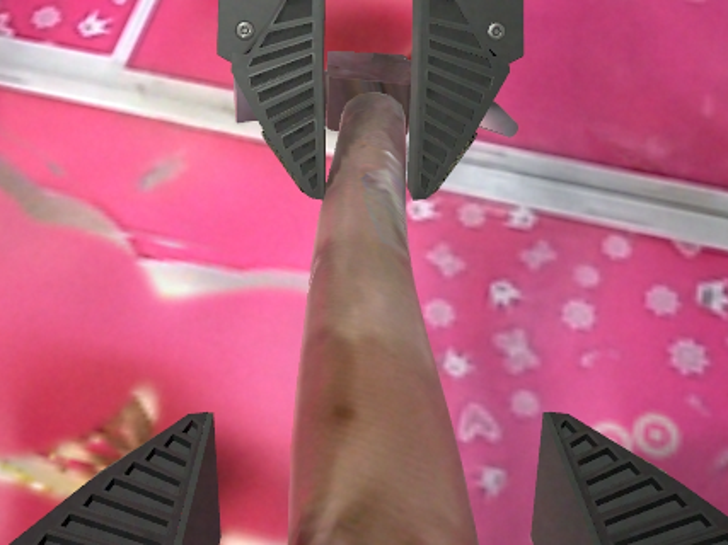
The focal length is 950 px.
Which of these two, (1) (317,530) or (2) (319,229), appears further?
(2) (319,229)

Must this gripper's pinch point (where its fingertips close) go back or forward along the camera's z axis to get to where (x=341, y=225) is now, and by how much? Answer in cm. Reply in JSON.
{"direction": "forward", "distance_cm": 7.2}

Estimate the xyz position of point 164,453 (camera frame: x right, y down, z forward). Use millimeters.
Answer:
(-33, 30, 154)

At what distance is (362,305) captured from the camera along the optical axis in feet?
0.683

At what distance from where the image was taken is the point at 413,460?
161 millimetres

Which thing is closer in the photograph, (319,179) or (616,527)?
(616,527)

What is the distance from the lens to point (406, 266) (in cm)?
23.6

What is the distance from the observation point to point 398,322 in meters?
0.204

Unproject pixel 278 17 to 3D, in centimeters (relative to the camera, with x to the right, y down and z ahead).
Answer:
(-2.4, -7.0, 26.2)

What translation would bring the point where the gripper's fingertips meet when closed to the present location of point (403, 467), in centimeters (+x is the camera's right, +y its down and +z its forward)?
(0.4, -0.3, -1.7)

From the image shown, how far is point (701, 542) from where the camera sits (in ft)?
0.450

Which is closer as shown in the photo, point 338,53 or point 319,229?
point 319,229

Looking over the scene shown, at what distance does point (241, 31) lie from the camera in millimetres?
261

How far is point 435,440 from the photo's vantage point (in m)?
0.169

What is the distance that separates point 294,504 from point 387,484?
0.062 feet

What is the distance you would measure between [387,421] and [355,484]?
0.017 meters

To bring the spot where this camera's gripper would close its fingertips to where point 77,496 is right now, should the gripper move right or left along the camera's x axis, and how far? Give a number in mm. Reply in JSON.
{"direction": "left", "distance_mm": 46}

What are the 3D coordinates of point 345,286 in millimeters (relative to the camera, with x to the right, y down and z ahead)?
(-4, 3, 218)

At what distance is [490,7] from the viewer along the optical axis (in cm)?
26.2

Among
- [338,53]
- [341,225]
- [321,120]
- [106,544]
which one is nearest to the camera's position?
[106,544]

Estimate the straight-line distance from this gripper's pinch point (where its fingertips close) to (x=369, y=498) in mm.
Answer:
24

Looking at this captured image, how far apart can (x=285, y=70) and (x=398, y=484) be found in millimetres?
146

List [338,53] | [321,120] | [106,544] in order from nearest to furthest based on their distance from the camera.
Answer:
[106,544], [321,120], [338,53]

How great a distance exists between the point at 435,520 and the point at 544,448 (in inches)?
1.09

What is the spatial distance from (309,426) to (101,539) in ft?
0.162

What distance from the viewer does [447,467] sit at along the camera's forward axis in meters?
0.165
